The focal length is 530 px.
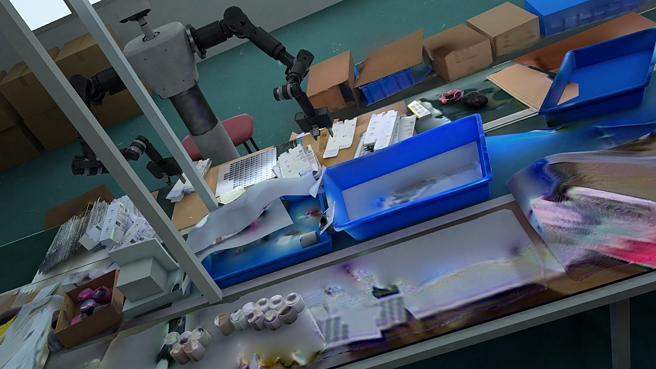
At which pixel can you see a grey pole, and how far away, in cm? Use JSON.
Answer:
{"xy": [111, 46], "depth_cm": 180.7}

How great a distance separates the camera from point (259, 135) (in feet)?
14.079

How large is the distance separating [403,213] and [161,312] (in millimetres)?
970

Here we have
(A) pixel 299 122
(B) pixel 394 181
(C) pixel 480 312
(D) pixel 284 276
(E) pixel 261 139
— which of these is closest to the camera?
(C) pixel 480 312

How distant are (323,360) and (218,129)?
1.553 m

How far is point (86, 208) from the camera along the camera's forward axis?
343.7 cm

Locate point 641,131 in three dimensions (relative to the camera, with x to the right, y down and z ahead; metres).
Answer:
(1.092, -0.185, 1.864)

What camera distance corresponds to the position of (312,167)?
2312mm

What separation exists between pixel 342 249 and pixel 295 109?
263.0 cm

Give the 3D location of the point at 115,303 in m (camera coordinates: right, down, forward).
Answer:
(-0.812, 0.454, 2.038)

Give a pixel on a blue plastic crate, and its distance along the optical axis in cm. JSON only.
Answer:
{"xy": [378, 225], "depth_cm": 189.3}

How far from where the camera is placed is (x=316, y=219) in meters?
2.102

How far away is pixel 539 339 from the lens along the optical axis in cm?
217.6

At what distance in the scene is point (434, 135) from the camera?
211.1cm

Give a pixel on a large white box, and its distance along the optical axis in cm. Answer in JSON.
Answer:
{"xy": [150, 285], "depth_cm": 197.9}

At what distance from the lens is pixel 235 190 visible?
2419mm

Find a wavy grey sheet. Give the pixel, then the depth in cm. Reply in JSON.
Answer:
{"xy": [240, 213], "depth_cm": 207.8}

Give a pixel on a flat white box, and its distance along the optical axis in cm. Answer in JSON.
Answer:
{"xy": [341, 139], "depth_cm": 245.5}

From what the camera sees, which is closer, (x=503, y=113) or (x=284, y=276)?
(x=284, y=276)

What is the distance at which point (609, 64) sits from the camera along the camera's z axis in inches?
86.55

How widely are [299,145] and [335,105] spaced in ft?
5.243
